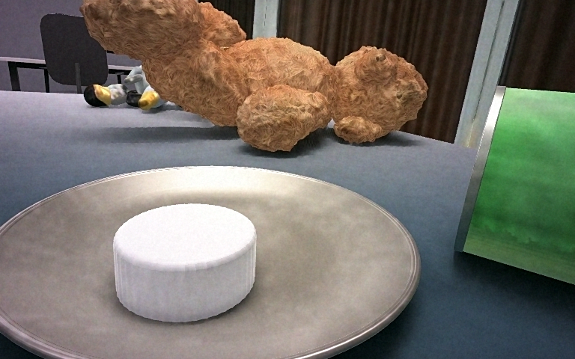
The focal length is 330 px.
(1) Please tell me whether the spot at pixel (x=422, y=262) or the brown teddy bear at (x=279, y=81) is farther from the camera.
Solution: the brown teddy bear at (x=279, y=81)
(2) distance camera the spot at pixel (x=410, y=210)
Report lengths in cm.
Solution: 17.7cm
(3) Is distance camera to the spot at pixel (x=25, y=176) smaller than 10cm? Return a boolean.
Solution: false
(4) camera to the spot at pixel (x=13, y=336) distance pls
Report lengths in cm.
Solution: 6.2cm
(5) Does the gap between the lens and the spot at pixel (x=370, y=38) exceed 100cm? Return a boolean.
Solution: false
(6) Depth estimate for the spot at pixel (x=540, y=88), please. Report lengths in cm.
Solution: 42.6cm
